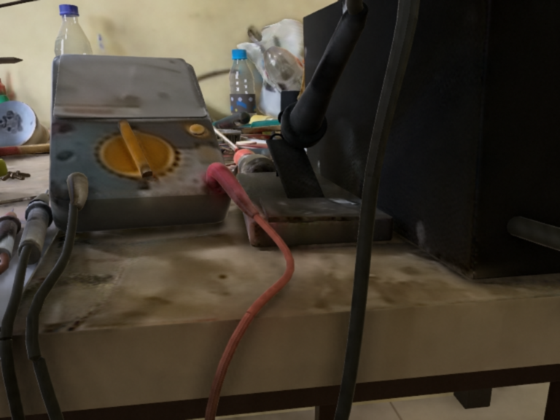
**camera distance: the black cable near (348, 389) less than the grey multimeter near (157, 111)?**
Yes

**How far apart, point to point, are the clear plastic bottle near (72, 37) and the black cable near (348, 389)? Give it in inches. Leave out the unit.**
33

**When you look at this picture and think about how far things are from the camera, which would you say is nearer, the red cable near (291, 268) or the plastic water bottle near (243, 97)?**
red cable

